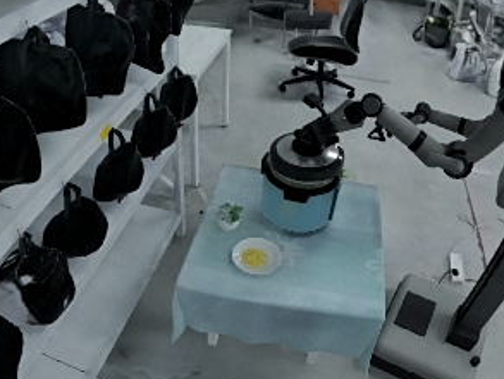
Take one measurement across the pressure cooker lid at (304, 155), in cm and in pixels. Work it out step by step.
Physical size: about 23.4 cm
Endpoints: (268, 155), (344, 155)
Apparent size = 344 - 268 = 76 px
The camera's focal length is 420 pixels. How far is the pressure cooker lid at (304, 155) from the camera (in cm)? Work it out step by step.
Distance = focal length * physical size / apparent size = 420 * 23.4 / 76 = 129.3 cm
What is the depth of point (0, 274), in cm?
90.4
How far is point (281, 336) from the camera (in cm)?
120.3
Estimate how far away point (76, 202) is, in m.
1.069
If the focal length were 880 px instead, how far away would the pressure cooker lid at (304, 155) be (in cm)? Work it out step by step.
Distance = focal length * physical size / apparent size = 880 * 23.4 / 76 = 270.9 cm
